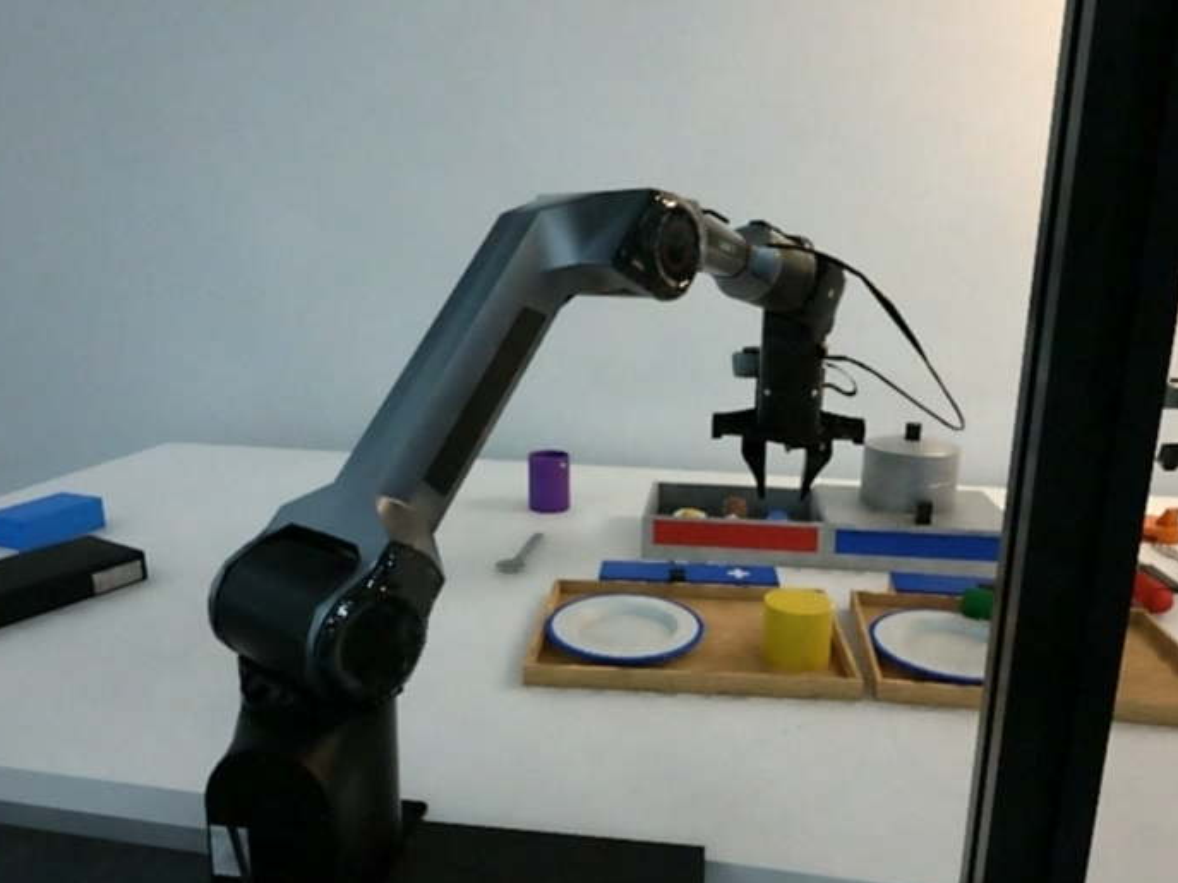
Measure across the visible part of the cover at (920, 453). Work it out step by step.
Actual size: about 9.2 cm
Opposite edges: (862, 453), (960, 453)
Apparent size = 960 - 862 = 98 px
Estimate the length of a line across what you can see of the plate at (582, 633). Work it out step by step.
Actual size: about 12.2 cm
Opposite edges: (546, 628), (704, 628)
Apparent size = 704 - 546 = 158 px
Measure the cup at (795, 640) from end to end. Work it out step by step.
Actual size: about 6.5 cm
Opposite edges: (794, 671), (799, 588)
Apparent size = sqrt((799 - 794)^2 + (671 - 588)^2) = 83 px
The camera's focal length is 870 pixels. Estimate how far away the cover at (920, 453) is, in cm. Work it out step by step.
Distance = focal length * actual size / apparent size = 870 * 9.2 / 98 = 81.7 cm
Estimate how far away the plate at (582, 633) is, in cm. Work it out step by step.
Distance = focal length * actual size / apparent size = 870 * 12.2 / 158 = 67.2 cm
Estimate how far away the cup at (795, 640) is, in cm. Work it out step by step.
Distance = focal length * actual size / apparent size = 870 * 6.5 / 83 = 68.1 cm
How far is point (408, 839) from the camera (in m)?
0.441
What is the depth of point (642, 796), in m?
0.494
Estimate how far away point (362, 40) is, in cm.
115.5
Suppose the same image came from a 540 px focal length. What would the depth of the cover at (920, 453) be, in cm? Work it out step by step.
Distance = focal length * actual size / apparent size = 540 * 9.2 / 98 = 50.7 cm
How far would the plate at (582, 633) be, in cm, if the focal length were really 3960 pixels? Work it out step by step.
Distance = focal length * actual size / apparent size = 3960 * 12.2 / 158 = 305.8 cm
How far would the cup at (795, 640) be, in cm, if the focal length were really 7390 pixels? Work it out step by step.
Distance = focal length * actual size / apparent size = 7390 * 6.5 / 83 = 578.7 cm
